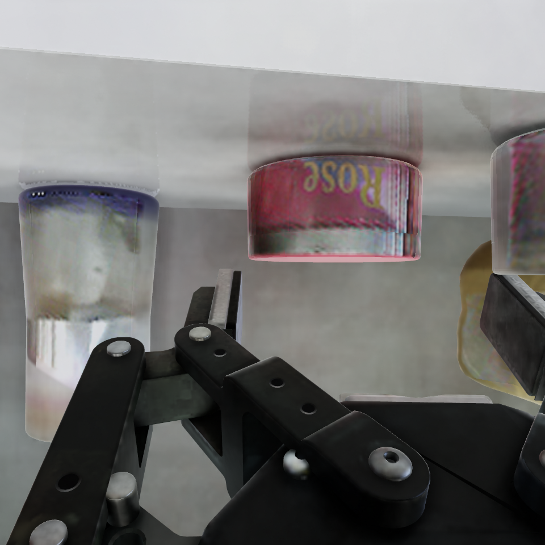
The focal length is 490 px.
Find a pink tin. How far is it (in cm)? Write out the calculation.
Pixel: (311, 182)
Opposite edges: (247, 196), (422, 195)
Size in the image = √((422 - 247)² + (196 - 195)²) = 175 px
Real size ≈ 6.2 cm
Depth = focal length · real size / size in the image = 490 · 6.2 / 175 = 17.4 cm
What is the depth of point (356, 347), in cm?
31.1
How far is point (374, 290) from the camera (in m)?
0.31
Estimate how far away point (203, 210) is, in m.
0.29
